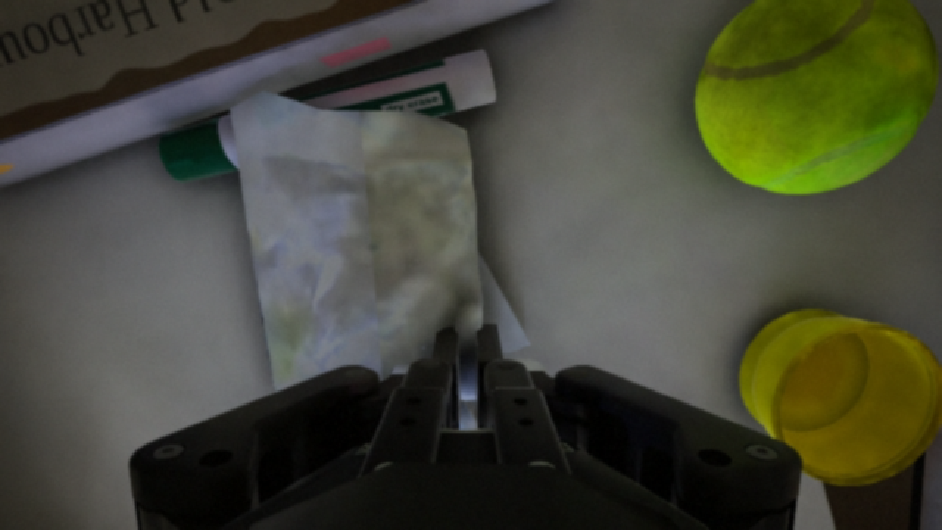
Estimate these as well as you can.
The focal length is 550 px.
Input: Which way is the yellow cup @ (816, 370) from the fingertips, left or right, and how far, in centimetres? Format: JSON Count left as positive.
Output: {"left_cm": -13.7}
Input: How far must the end effector move forward until its tips are level with the yellow cup @ (816, 370), in centimetres? Format: JSON
Output: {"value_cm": 2.2}
Input: On the wrist camera, does the arm need to shift up or down to be pointed dead at the yellow cup @ (816, 370)? Format: JSON
Output: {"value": "down"}
